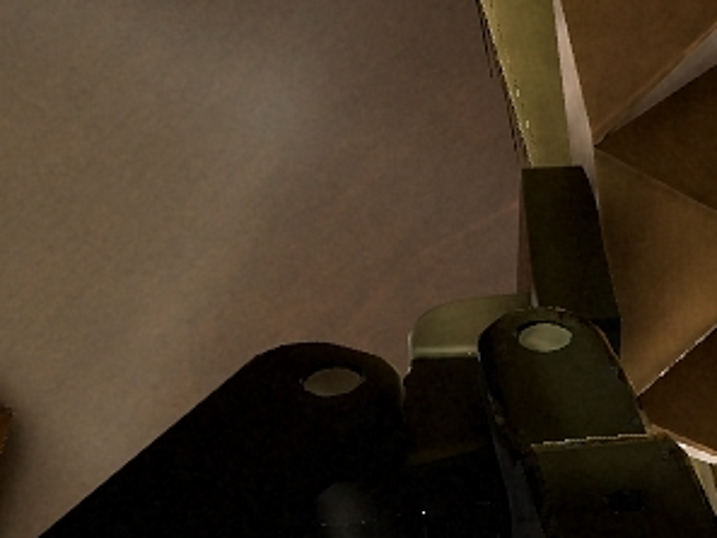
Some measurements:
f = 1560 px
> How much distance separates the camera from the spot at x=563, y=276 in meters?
0.147 m.
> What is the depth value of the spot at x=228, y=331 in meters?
0.343 m.
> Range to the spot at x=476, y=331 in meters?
0.143 m.
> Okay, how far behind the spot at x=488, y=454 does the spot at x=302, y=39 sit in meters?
0.186 m.
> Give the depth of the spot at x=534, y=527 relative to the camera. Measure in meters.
0.103 m.
